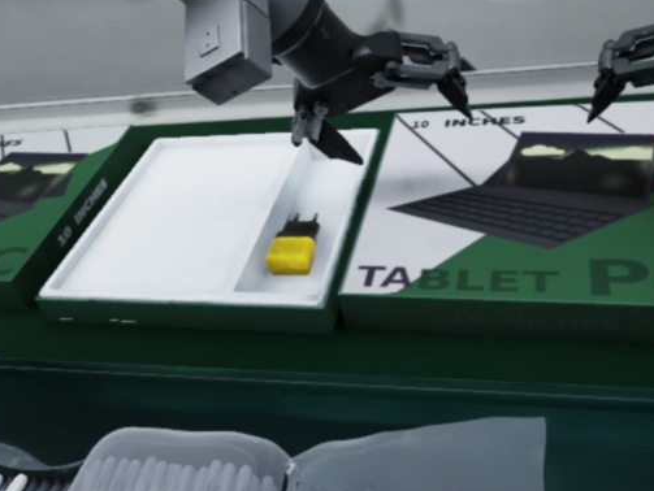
Operator: From the camera, how far is the spot at column 364, row 182?
Robot: 25.7 inches
Operator: What is the distance between the camera and the spot at column 538, row 201?
Robot: 22.5 inches
Operator: The box lid at column 615, row 191 to the charger at column 298, row 243, how far?
Robot: 10.4 inches
Operator: Depth reading at the spot at column 13, row 159?
Robot: 32.0 inches
Operator: Using depth, how far is the spot at column 563, row 387 from the spot at column 364, row 182?
Robot: 10.8 inches
